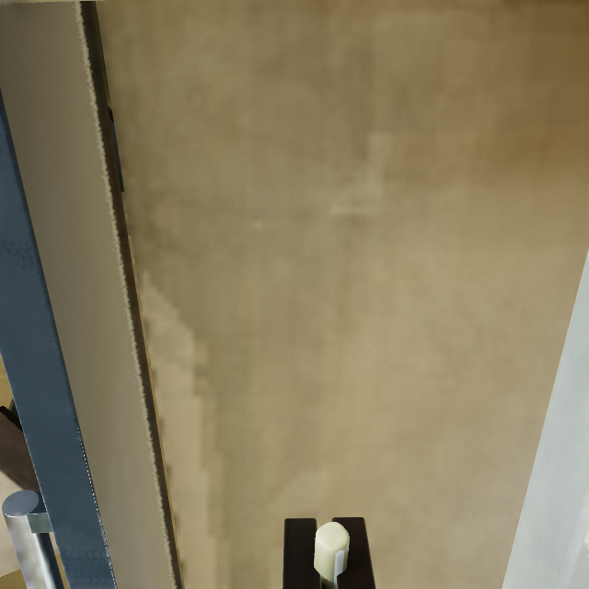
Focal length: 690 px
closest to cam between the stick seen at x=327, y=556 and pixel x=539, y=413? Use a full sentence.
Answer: In this photo, of the stick seen at x=327, y=556 and pixel x=539, y=413, the one closer to the camera is the stick seen at x=327, y=556.
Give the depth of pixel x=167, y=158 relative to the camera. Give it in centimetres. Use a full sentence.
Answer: The depth of pixel x=167, y=158 is 32.2 centimeters.
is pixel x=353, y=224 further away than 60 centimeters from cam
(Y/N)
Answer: N
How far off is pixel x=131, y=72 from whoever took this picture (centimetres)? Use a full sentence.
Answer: Measured from the camera, pixel x=131, y=72 is 30.0 centimeters away.
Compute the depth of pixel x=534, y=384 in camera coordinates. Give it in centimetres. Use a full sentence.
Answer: As far as I can tell, pixel x=534, y=384 is 41.7 centimeters from the camera.
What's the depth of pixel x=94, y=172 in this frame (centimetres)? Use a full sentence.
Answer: Pixel x=94, y=172 is at a depth of 28.4 centimeters.
